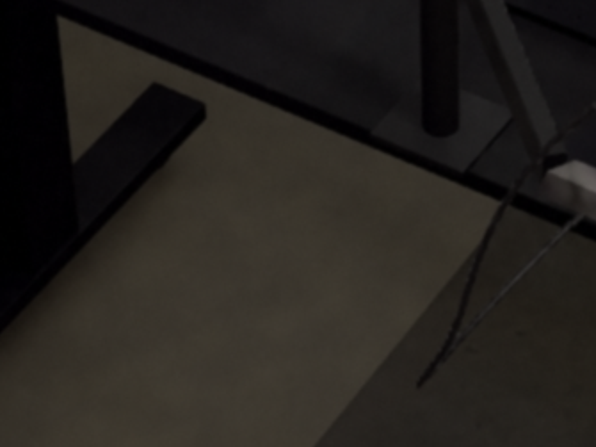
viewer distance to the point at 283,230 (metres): 4.06
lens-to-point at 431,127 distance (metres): 2.95
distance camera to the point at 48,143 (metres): 3.86
